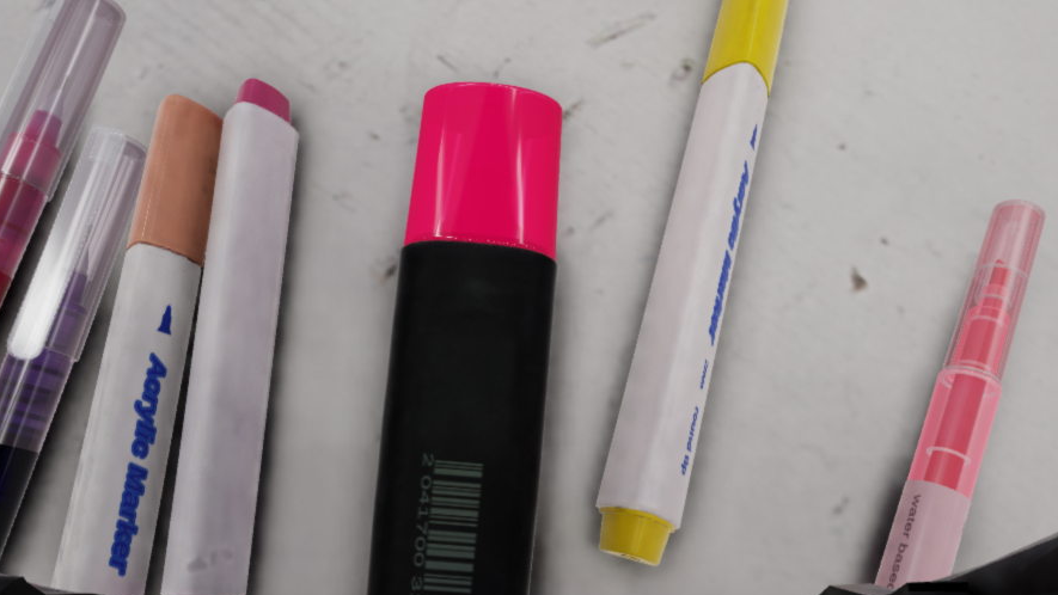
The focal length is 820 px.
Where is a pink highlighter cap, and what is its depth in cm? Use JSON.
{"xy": [512, 197], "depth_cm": 14.0}
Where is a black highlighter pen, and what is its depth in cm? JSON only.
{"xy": [452, 330], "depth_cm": 13.3}
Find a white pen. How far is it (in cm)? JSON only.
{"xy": [249, 169], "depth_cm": 14.7}
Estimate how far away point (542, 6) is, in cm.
17.3
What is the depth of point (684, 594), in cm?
13.7
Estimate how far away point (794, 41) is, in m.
0.171
